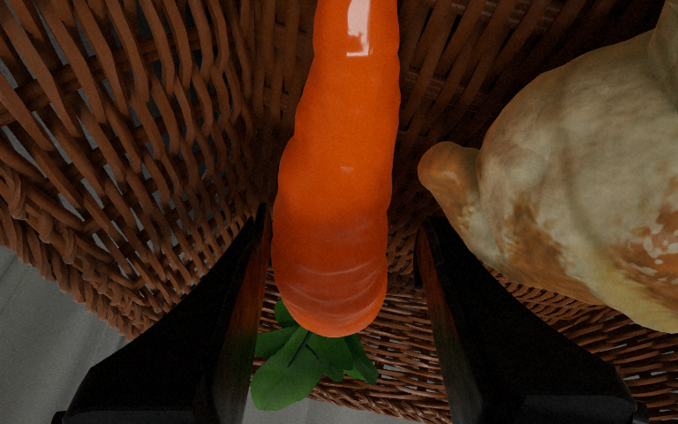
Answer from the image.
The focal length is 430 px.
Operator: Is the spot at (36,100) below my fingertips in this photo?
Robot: No.
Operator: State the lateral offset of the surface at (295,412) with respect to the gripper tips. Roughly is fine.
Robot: To be in line with the surface at (295,412), the fingertips should slide 0.04 m to the left.
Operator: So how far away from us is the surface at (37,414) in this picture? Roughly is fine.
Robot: The depth at the surface at (37,414) is 0.33 m.
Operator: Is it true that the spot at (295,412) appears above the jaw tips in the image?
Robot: No.
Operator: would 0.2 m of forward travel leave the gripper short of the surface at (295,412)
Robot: No
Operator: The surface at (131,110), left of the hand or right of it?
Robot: In this image, the surface at (131,110) sits on the gripper's left.
